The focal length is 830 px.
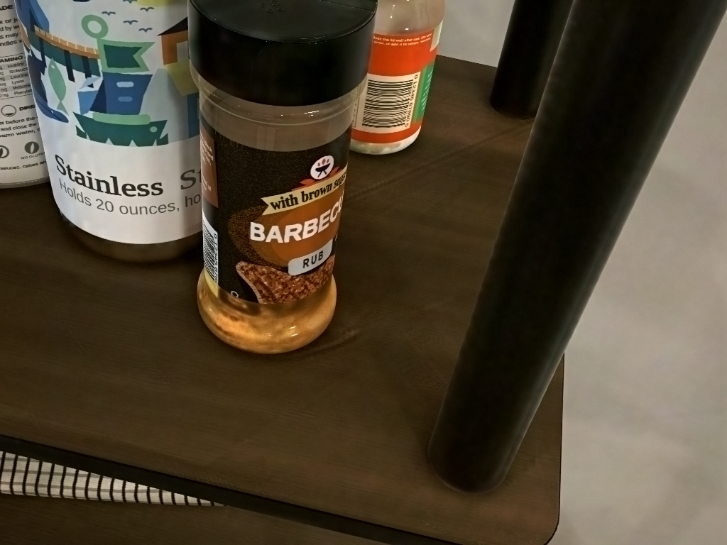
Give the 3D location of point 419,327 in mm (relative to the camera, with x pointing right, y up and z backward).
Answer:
(23, -22, -339)

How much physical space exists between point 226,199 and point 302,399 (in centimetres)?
8.3

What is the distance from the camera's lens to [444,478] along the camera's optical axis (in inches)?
11.35

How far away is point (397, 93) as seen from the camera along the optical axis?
0.384m

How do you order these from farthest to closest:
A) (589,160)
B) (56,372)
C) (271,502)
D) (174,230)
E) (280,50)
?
(174,230)
(56,372)
(271,502)
(280,50)
(589,160)

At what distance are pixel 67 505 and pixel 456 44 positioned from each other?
1.475ft

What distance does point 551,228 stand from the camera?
7.83 inches

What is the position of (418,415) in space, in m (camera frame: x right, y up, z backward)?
(0.020, -0.053, -0.309)

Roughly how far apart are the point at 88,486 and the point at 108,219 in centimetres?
38.2

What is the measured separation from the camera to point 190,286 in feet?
1.113

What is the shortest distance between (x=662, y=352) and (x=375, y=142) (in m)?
0.452

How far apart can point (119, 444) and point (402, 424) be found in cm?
10.0

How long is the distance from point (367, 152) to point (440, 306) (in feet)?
0.326

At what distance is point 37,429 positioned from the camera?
0.940 ft

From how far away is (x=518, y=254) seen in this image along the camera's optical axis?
0.690 ft

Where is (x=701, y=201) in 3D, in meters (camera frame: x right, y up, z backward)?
(0.257, 0.054, -0.631)

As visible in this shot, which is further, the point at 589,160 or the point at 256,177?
the point at 256,177

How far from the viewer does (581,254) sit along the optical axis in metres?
0.203

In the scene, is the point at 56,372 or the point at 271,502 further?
the point at 56,372

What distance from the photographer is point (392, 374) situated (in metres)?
0.321

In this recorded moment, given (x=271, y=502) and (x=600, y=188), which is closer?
(x=600, y=188)

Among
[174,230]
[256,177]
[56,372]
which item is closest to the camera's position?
[256,177]

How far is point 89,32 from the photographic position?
0.863 ft
